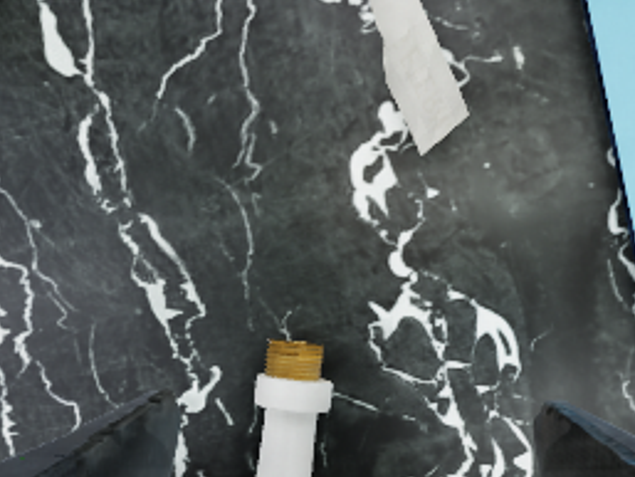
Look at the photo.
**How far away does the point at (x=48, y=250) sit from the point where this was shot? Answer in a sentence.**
The point at (x=48, y=250) is at a depth of 24.3 centimetres.

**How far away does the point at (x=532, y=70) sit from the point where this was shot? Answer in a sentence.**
The point at (x=532, y=70) is at a depth of 24.0 centimetres.

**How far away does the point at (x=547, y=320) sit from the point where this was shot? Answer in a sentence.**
The point at (x=547, y=320) is at a depth of 22.8 centimetres.

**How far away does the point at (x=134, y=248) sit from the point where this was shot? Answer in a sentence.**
The point at (x=134, y=248) is at a depth of 24.1 centimetres.

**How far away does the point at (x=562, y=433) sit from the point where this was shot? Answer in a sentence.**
The point at (x=562, y=433) is at a depth of 12.5 centimetres.

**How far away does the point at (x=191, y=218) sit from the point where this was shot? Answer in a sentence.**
The point at (x=191, y=218) is at a depth of 24.1 centimetres.

